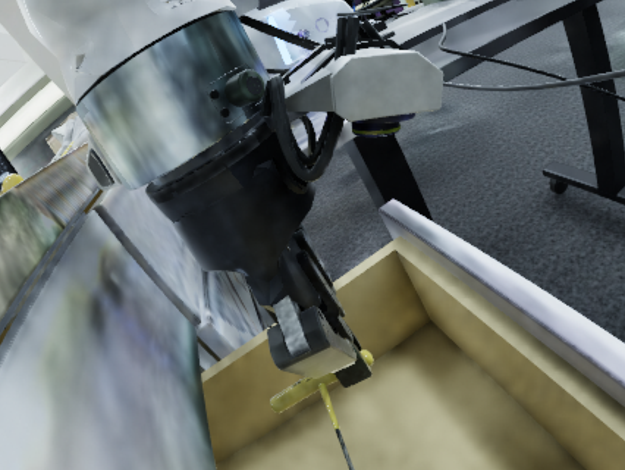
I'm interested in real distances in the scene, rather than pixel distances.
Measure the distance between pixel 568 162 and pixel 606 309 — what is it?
73.6cm

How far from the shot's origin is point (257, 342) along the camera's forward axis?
0.336 meters

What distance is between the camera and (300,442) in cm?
34.3

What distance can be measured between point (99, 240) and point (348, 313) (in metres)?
0.213

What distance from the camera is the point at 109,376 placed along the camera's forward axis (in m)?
0.185

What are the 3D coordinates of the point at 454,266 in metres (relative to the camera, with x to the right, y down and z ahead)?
(0.097, 0.021, 0.268)

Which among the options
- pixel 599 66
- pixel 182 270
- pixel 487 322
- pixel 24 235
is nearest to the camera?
pixel 24 235

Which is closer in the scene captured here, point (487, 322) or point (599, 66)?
point (487, 322)

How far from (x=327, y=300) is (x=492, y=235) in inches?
46.80

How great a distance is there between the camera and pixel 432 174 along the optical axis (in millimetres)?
1775

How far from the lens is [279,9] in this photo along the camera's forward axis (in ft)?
1.710

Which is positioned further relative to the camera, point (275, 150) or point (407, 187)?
point (407, 187)

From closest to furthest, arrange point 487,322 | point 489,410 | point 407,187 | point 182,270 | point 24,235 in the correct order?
1. point 24,235
2. point 487,322
3. point 489,410
4. point 182,270
5. point 407,187

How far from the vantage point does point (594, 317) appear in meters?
0.818

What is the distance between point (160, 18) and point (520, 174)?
1567 mm

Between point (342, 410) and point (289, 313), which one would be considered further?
point (342, 410)

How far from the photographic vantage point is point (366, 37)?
0.619 ft

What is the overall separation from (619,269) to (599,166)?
29.9 centimetres

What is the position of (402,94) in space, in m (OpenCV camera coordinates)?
(0.031, -0.050, 0.137)

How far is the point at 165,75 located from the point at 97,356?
0.463ft

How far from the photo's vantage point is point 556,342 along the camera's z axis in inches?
7.09

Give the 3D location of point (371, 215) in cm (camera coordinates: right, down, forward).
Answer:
(25.7, -8.6, 175.8)

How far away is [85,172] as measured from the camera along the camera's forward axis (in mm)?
296
